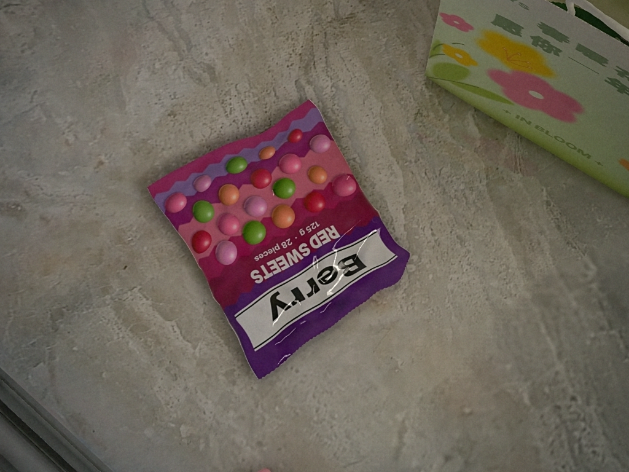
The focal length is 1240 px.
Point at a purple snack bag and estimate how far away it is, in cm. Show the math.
Pixel: (232, 213)
Opposite edges: (233, 142), (337, 322)
Size in the image = √((337 - 233)² + (322 - 142)²) = 208 px
Physical size ≈ 14.8 cm
Distance = focal length · physical size / size in the image = 1240 · 14.8 / 208 = 88.2 cm
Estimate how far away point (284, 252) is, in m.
0.86
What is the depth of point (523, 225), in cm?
89.1
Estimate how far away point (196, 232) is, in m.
0.86
